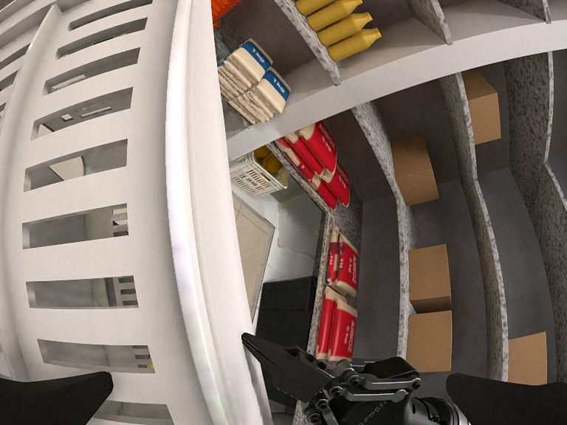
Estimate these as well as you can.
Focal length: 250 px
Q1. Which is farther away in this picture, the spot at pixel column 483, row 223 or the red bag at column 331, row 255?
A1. The red bag at column 331, row 255

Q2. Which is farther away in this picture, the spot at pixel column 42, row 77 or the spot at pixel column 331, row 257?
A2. The spot at pixel column 331, row 257

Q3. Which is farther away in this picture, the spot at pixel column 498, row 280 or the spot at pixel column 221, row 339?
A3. The spot at pixel column 498, row 280

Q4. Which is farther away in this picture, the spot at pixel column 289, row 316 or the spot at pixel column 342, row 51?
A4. The spot at pixel column 289, row 316

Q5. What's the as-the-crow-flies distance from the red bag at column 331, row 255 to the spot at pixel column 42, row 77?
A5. Approximately 160.0 cm

